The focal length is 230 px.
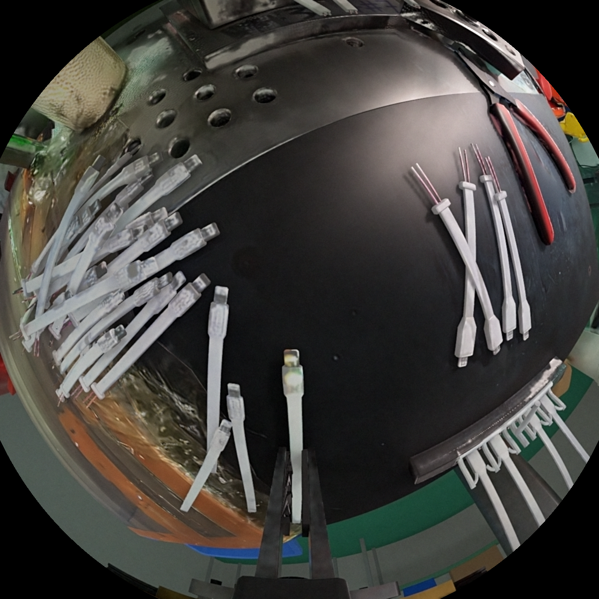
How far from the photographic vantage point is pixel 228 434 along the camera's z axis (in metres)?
0.104

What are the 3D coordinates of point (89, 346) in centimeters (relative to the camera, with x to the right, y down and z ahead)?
(-11.9, 2.7, 8.8)

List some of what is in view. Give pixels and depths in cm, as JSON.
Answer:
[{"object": "white cable", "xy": [180, 245], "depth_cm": 9.0}, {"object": "red handled pliers", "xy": [542, 221], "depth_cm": 8.4}]

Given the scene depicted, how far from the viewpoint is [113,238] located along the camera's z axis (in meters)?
0.079

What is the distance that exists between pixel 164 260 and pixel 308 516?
12.8cm

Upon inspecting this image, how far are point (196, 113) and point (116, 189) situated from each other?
0.200 ft

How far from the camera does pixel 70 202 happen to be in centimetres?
6.7

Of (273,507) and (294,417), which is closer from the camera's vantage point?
(273,507)

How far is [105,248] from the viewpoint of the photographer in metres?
0.079

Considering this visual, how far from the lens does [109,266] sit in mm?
83

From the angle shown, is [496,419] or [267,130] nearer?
[267,130]

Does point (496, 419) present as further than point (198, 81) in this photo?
Yes

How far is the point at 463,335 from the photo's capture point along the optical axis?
0.099 meters

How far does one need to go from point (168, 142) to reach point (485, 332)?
0.675 feet

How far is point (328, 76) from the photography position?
0.079 meters

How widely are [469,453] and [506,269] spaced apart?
126 millimetres

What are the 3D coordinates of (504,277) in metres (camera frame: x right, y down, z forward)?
(0.121, -0.013, 0.096)

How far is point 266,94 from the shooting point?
86 mm
